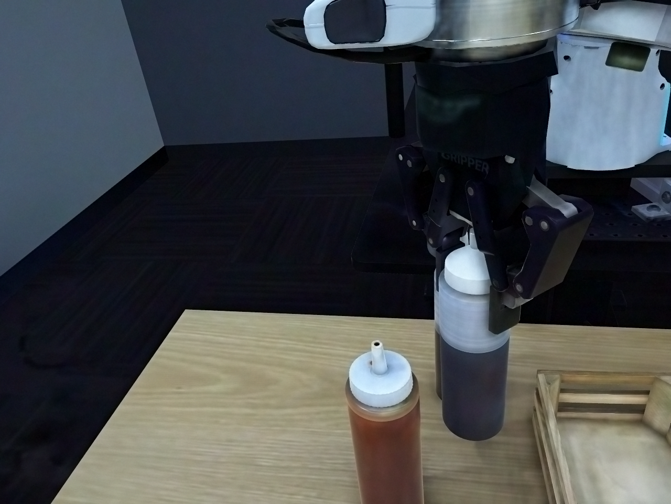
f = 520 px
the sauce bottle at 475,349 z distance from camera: 352 millimeters.
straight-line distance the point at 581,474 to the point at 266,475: 260 millimeters.
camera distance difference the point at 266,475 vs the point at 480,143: 192 millimeters.
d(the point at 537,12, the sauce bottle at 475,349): 211 millimeters.
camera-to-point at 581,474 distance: 418 millimeters.
